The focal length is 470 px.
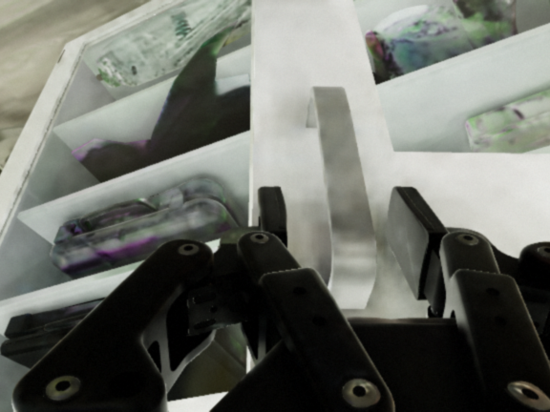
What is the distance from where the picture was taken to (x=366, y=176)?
203mm

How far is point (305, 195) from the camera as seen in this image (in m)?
0.19

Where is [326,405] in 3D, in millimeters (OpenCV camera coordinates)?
(8, 30, 72)

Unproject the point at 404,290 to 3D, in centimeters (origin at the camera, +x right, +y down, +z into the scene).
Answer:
(4.5, 2.9, 16.7)

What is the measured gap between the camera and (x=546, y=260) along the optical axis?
0.12 meters

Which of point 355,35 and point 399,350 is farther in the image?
point 355,35

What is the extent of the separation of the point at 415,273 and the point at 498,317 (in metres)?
0.05

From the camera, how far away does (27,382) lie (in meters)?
0.08

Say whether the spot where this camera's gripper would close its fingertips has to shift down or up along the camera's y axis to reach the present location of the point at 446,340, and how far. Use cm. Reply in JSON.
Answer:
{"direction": "down", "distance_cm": 2.5}

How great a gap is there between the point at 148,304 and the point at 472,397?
6.3 cm

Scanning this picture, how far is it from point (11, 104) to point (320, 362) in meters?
1.74

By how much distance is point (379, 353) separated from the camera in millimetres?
90

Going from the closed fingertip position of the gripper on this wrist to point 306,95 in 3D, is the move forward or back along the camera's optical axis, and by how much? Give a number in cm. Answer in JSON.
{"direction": "forward", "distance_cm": 6.6}

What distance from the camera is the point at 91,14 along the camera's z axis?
1315 millimetres

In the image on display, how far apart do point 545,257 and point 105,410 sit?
0.350 feet

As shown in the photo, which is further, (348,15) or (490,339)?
(348,15)

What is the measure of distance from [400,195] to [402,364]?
0.265 ft

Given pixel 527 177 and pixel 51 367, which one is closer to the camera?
pixel 51 367

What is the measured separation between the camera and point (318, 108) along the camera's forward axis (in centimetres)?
19.1

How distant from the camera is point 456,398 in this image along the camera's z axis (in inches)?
3.21

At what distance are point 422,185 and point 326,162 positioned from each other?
0.05 metres

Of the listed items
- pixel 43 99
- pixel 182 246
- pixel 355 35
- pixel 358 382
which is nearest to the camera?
pixel 358 382

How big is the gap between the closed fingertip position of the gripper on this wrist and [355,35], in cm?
14.8

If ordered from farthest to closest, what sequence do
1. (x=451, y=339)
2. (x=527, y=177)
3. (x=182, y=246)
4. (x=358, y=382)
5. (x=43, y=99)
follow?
(x=43, y=99), (x=527, y=177), (x=182, y=246), (x=451, y=339), (x=358, y=382)

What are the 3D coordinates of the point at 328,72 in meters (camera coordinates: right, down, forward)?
(0.028, -0.071, 0.253)

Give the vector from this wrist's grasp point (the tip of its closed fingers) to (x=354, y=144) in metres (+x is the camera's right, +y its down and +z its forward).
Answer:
(0.008, -0.025, 0.004)

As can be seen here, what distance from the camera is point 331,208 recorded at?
156mm
